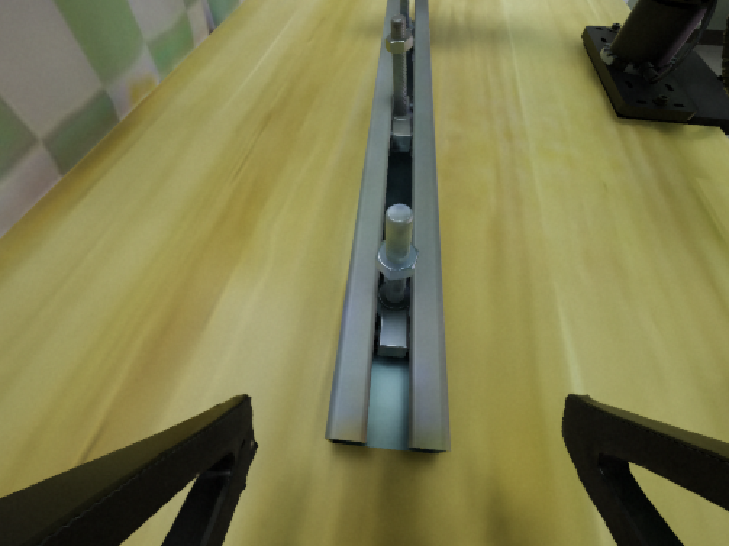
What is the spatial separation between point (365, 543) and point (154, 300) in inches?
7.57

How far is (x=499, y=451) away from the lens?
0.530 ft

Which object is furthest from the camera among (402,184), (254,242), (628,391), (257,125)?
(257,125)

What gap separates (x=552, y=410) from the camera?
0.172 meters

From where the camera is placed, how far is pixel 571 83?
0.360m

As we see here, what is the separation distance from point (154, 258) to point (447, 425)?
228mm

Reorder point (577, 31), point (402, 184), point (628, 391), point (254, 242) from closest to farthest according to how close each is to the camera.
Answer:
1. point (628, 391)
2. point (254, 242)
3. point (402, 184)
4. point (577, 31)

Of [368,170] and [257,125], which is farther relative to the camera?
[257,125]

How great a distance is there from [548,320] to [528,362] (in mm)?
35

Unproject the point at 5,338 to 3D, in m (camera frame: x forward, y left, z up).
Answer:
(0.195, 0.230, -0.042)

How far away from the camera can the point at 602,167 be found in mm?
281

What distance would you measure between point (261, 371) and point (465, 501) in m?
0.128

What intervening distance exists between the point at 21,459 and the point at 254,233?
0.178 metres

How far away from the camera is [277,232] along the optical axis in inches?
9.46

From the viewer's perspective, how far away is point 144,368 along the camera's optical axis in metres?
0.185

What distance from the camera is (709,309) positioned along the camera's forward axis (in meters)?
0.205

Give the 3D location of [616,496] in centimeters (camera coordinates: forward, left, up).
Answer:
(6.5, -5.4, -4.7)

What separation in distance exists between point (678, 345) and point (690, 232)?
0.109 meters

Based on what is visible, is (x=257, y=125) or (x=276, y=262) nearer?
(x=276, y=262)

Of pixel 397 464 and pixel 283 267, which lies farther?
pixel 283 267

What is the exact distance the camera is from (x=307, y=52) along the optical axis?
0.402 metres

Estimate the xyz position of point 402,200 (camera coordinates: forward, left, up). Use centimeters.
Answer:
(25.6, -3.2, 6.1)

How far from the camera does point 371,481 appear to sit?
15.5 centimetres
